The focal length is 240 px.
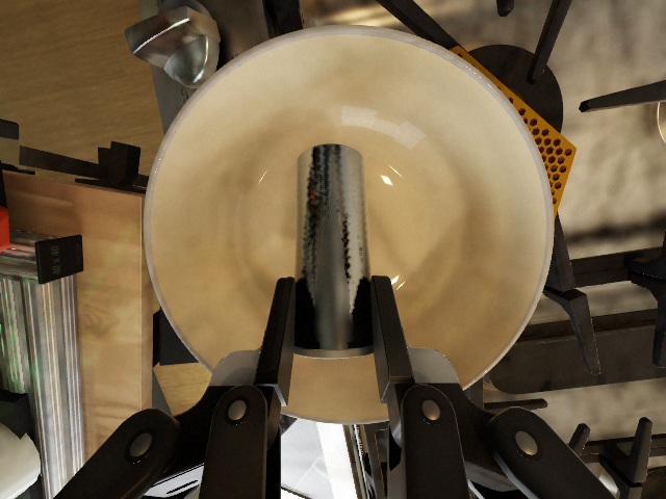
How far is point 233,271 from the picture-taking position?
0.162 m

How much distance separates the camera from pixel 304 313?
86mm

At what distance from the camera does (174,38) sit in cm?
15.2

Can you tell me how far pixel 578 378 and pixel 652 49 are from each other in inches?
12.43

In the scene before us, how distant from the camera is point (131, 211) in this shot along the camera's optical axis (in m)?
0.245

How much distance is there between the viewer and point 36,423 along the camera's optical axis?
0.859 ft

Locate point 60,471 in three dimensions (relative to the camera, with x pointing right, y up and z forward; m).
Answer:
(-0.329, -0.268, 0.289)

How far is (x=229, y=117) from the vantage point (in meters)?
0.109

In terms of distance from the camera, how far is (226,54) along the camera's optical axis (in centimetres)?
16.9

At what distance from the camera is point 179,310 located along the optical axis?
0.119 m

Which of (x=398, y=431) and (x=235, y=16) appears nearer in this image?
(x=398, y=431)

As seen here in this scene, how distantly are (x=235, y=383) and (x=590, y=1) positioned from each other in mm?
368

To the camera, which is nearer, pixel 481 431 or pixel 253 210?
pixel 481 431

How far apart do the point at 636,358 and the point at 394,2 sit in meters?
0.394

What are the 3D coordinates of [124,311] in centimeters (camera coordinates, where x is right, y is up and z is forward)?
(-23.6, -7.0, 27.1)

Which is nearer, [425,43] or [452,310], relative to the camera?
[425,43]

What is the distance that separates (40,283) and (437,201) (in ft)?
1.152
